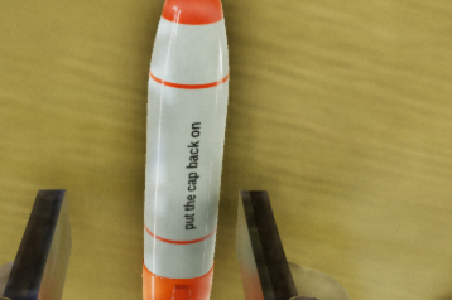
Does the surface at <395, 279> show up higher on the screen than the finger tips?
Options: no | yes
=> no
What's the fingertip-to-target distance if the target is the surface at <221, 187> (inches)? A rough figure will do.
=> 1 in
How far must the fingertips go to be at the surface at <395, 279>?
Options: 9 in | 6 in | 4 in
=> 4 in
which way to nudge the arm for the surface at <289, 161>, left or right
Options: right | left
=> right
